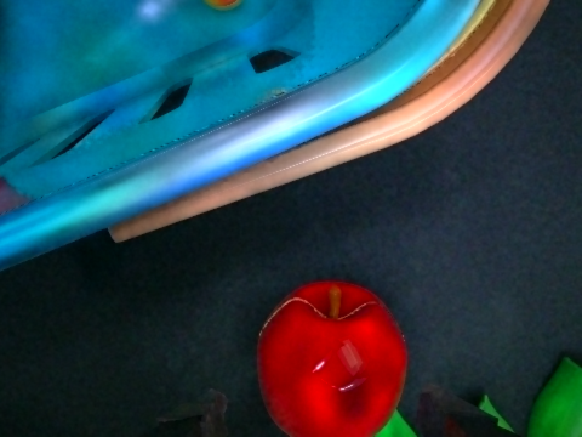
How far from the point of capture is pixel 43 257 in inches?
9.76

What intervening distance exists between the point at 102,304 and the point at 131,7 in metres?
0.114

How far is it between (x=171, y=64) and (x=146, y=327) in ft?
0.338

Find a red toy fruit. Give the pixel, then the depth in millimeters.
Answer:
(338, 296), 212 millimeters

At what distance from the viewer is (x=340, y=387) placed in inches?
7.65

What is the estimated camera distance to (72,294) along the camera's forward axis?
0.820 feet

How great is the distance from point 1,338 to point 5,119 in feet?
0.287

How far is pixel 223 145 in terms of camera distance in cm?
10.7

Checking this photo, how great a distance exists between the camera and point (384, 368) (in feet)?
0.653

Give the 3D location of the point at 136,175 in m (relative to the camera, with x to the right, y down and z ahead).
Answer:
(-0.027, -0.007, 0.109)

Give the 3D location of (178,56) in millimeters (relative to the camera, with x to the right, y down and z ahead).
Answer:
(-41, -60, 230)

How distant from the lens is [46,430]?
261 mm

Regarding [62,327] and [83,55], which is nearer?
[83,55]

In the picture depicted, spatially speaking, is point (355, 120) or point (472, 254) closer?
point (355, 120)

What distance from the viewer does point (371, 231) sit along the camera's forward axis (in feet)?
0.792

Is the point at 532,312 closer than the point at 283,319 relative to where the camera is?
No

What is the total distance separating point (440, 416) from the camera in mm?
179

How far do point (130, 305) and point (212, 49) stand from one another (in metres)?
0.105
